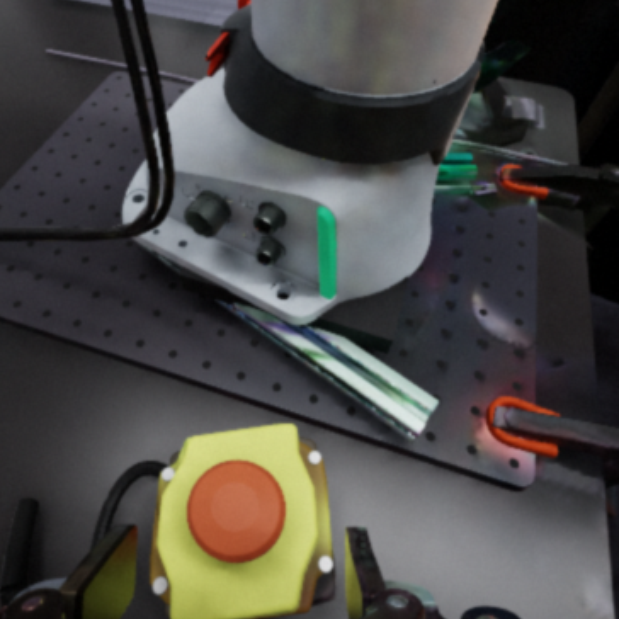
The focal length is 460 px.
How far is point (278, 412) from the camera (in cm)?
30.2
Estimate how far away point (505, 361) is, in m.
0.315
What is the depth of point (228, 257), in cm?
30.4
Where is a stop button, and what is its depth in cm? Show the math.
Location: (220, 567)
Edges: (153, 538), (329, 520)
Apparent size = √((329 - 153)² + (538 - 520)²) = 177 px
Real size ≈ 8.5 cm
Depth = focal length × real size / apparent size = 460 × 8.5 / 177 = 22.1 cm
